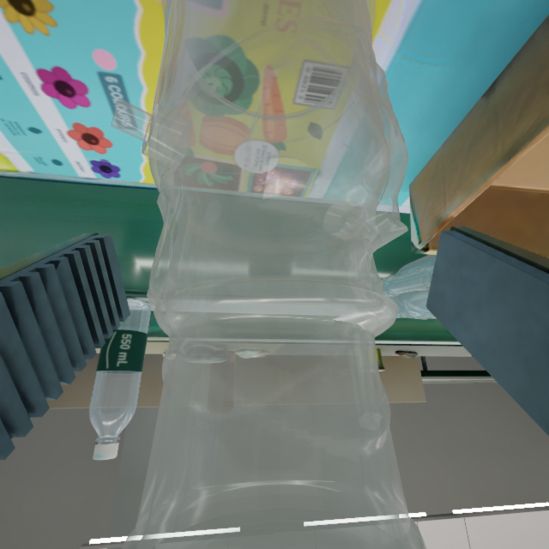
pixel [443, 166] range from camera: 179 mm
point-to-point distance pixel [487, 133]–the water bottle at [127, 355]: 491 mm
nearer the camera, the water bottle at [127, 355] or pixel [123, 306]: Pixel [123, 306]
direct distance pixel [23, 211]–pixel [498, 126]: 367 mm
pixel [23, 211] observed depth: 281 mm
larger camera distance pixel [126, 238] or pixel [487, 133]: Pixel [126, 238]
